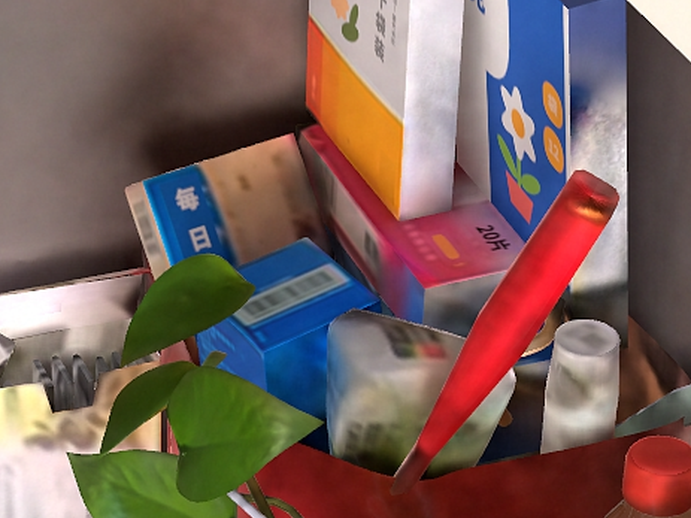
Check whether the distance from the camera to the translucent white container at <593, 384> is below 2 ft.
[A] Yes
[B] No
Answer: [B]
Pick the farther one: point <170, 145> or the green plant at <154, 511>.
[A] point <170, 145>
[B] the green plant at <154, 511>
Answer: [A]
In this picture, how far from the camera is point <532, 161>?
[A] 1.2 ft
[B] 8.6 ft
[C] 2.3 ft
[D] 4.5 ft
Answer: [D]
